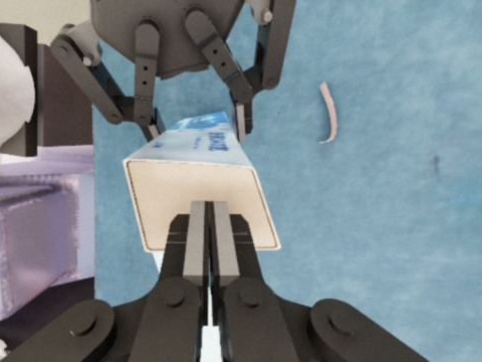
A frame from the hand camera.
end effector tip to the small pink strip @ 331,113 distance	10.1 inches
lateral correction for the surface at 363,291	Right
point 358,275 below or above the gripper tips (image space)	Below
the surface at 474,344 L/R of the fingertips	Right
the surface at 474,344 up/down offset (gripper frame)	10.4 inches down
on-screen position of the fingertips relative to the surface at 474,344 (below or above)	Above
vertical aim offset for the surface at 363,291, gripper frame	8.5 inches down
